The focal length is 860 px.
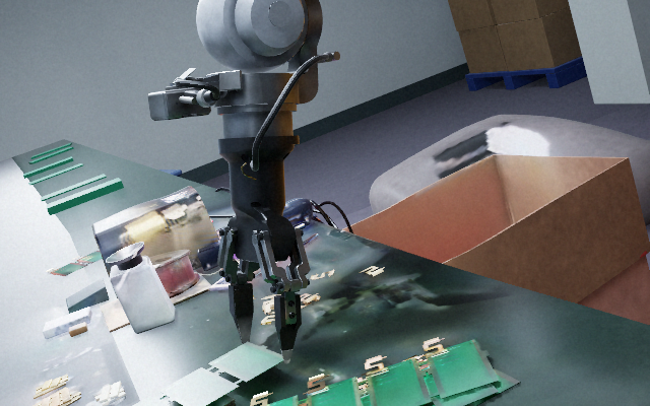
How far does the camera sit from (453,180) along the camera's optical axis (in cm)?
182.8

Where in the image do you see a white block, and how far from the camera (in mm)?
(74, 319), 1117 mm

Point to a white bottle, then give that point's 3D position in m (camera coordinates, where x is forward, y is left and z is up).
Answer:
(154, 305), at (1.004, 0.199, -0.120)

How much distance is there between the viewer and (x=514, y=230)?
1.455m

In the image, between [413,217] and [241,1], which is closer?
[241,1]

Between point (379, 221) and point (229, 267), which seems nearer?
point (229, 267)

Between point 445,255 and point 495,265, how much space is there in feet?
1.267

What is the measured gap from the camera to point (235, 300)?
805mm

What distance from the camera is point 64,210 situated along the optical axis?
2168 mm

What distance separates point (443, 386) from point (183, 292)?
1.772 ft

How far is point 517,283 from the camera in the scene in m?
1.460

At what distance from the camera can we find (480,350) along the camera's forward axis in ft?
2.203

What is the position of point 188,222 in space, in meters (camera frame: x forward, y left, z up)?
(1.197, 0.191, -0.028)

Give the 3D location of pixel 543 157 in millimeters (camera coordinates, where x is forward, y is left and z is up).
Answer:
(1779, -454, 94)

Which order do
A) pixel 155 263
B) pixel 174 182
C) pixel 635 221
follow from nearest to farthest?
pixel 155 263 → pixel 635 221 → pixel 174 182

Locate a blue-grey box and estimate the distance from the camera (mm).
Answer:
[87, 297], 1196 mm

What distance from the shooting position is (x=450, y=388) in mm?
630

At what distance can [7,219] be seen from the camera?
2351 millimetres

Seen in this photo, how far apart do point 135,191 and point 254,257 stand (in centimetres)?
139.5

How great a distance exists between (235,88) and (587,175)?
45.30 inches

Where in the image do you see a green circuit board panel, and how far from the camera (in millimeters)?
(248, 356), 776 millimeters
